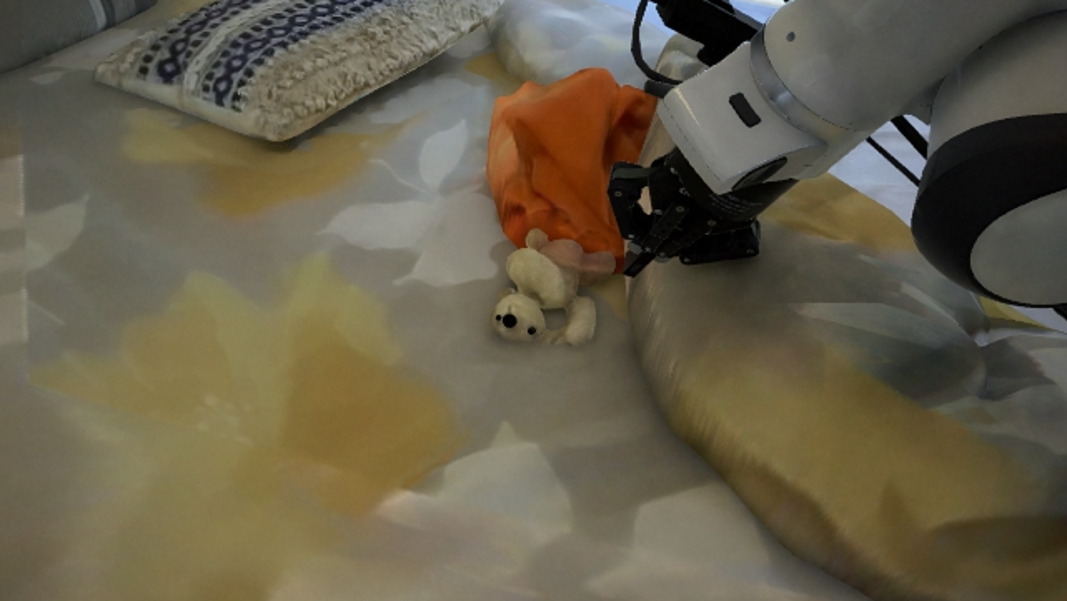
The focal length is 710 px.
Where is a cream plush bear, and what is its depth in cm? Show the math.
Position in the image: (533, 270)
Edge pixels: (512, 281), (595, 308)
Size in pixels = √((595 − 512)² + (308 − 281)²) = 87 px
Actual size ≈ 8.7 cm
Depth = focal length × actual size ÷ size in pixels = 710 × 8.7 ÷ 87 = 71.0 cm
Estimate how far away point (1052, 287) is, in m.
0.31
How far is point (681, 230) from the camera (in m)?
0.53
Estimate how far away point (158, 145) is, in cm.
94.3
